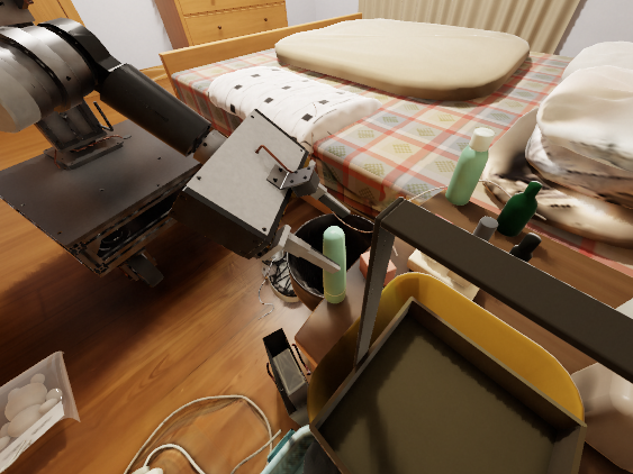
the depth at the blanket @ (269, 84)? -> about 106.6 cm
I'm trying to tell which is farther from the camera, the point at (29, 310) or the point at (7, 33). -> the point at (29, 310)
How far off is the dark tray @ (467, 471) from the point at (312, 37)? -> about 181.8 cm
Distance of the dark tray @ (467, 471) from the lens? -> about 24.1 cm
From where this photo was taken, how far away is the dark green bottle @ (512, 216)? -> about 45.1 cm
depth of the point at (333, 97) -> about 96.3 cm
